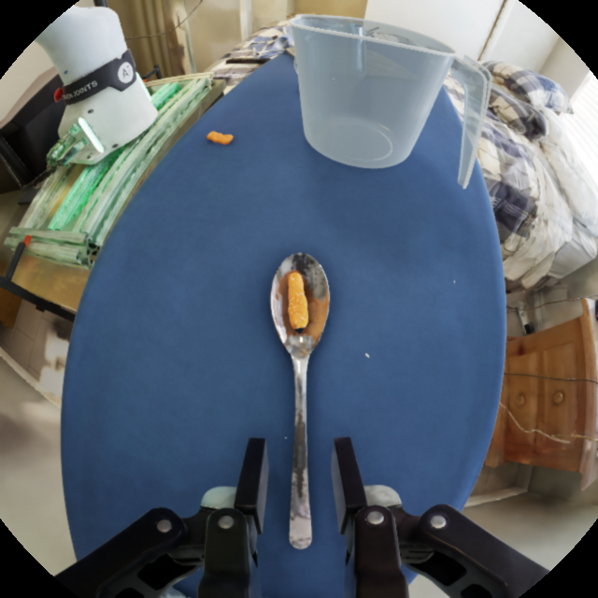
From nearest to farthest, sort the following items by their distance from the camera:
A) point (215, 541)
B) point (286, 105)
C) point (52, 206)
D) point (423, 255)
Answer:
point (215, 541) < point (423, 255) < point (286, 105) < point (52, 206)

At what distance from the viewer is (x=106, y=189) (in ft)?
0.860

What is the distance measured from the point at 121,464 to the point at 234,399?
9.3 centimetres

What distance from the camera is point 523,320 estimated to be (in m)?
1.124

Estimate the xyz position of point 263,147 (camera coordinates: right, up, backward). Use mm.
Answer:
(-32, 140, -205)

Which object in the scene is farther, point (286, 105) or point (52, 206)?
point (52, 206)

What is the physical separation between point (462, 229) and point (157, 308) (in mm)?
238

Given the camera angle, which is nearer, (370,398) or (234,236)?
(370,398)

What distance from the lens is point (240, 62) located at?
588 millimetres

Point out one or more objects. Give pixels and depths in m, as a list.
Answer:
- white pillow (562, 183): 0.533 m
- silver spoon (300, 361): 0.133 m
- translucent measuring cup (390, 74): 0.102 m

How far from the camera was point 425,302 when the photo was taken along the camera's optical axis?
0.153 m

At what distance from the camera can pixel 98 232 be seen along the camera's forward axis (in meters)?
0.268

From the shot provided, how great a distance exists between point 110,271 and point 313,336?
159 mm

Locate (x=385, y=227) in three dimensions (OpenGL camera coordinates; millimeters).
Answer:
(63, 52, -173)

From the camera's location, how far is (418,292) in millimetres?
155

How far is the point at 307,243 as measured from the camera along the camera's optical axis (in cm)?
16.6

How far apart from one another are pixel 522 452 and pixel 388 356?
1.191 meters

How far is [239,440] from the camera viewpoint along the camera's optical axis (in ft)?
0.399
